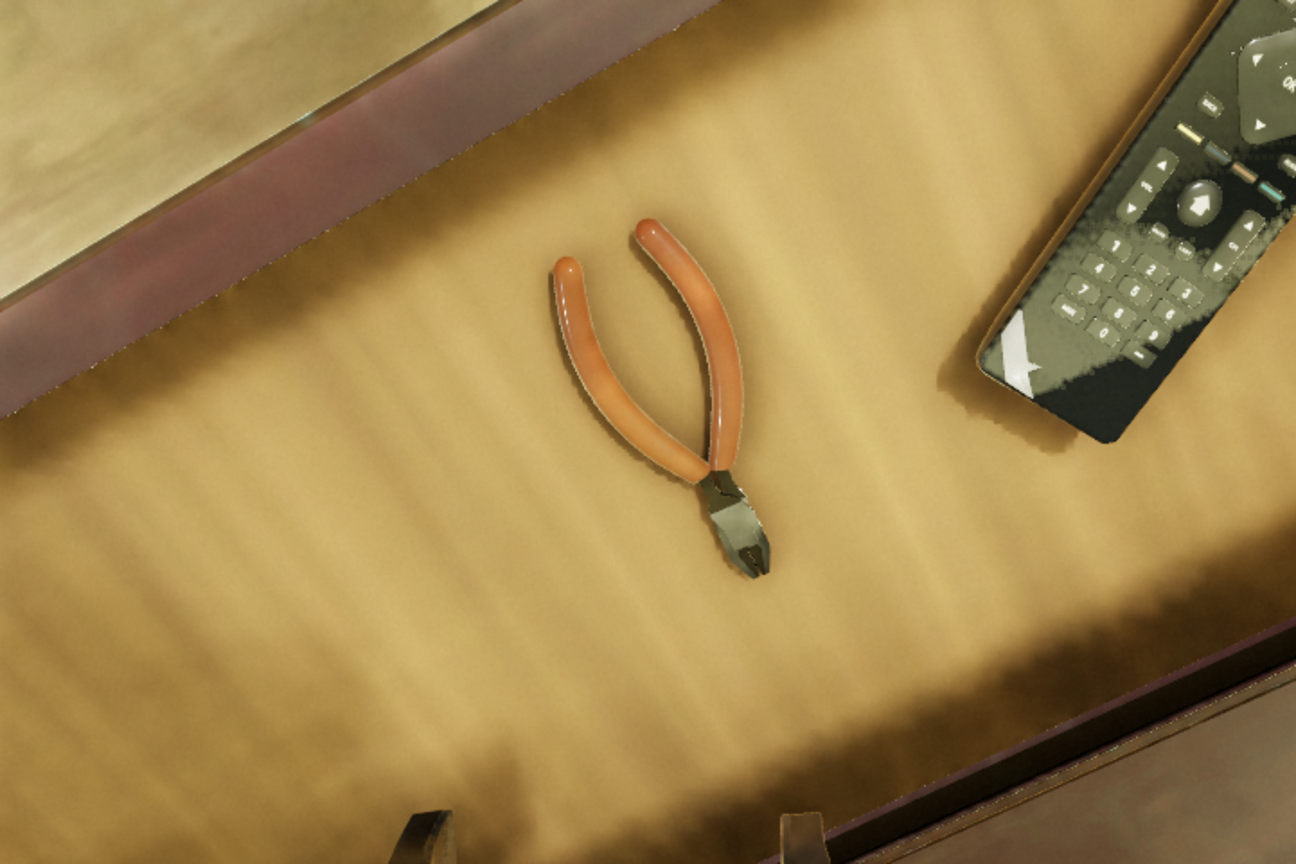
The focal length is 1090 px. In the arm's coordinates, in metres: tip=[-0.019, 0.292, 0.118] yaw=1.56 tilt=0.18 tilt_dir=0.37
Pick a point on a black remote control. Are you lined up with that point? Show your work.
Black remote control: pixel (1226, 169)
Spot straight below the gripper: (615, 458)
Error right in the image ≈ 0.177 m
Error up in the image ≈ 0.095 m
Image right, in the arm's axes = (cos(yaw), sin(yaw)) = (cos(1.56), sin(1.56)) = (0.011, 1.000)
Image up, in the arm's axes = (-sin(yaw), cos(yaw)) = (-1.000, 0.011)
Move = error right × image right + error up × image up = 0.177 × (0.011, 1.000) + 0.095 × (-1.000, 0.011) = (-0.093, 0.178) m
Target = tip + move = (-0.019, 0.292) + (-0.093, 0.178) = (-0.112, 0.470) m
Length of the move = √((-0.093)² + 0.178²) = 0.201 m
Lined up (within 0.02 m)? 0.201 ≥ 0.02, so no
